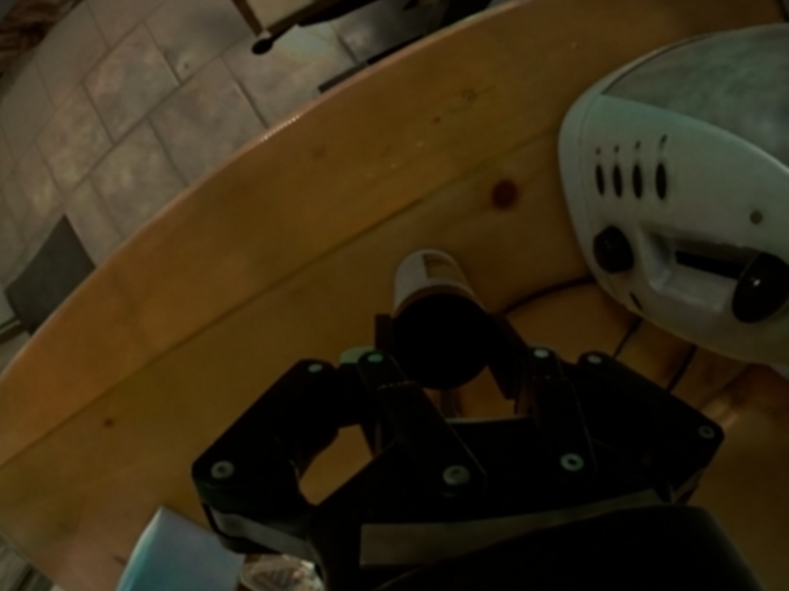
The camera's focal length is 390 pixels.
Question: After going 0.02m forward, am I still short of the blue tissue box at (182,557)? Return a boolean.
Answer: True

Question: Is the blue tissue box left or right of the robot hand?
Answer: Left

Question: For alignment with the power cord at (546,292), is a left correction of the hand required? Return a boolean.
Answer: False

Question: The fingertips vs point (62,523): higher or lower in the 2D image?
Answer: Higher

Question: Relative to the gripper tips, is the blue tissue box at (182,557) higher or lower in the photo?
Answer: Lower

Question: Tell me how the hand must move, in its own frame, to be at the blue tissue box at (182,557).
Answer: Left 0.220m, then down 0.281m, then forward 0.037m

